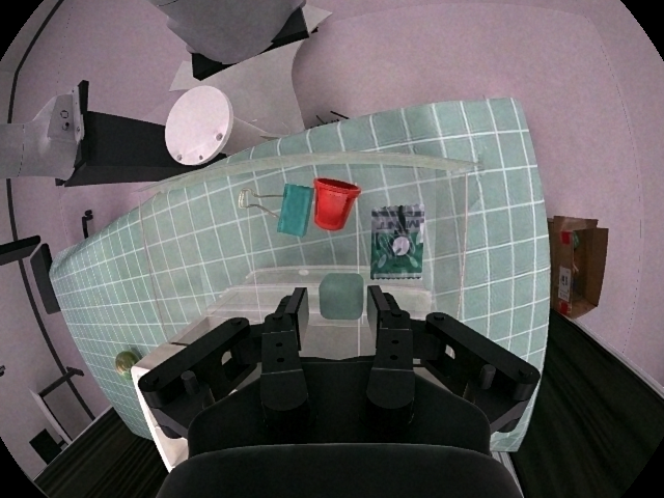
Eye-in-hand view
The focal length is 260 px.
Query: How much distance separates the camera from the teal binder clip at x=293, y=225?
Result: 174 mm.
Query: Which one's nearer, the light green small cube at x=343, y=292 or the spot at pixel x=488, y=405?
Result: The spot at pixel x=488, y=405.
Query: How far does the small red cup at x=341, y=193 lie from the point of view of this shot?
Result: 146 mm.
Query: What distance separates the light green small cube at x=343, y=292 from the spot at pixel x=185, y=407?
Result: 113 mm.
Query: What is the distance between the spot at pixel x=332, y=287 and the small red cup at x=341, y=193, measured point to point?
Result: 58 mm.
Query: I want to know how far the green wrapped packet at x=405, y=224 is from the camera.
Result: 164 mm.
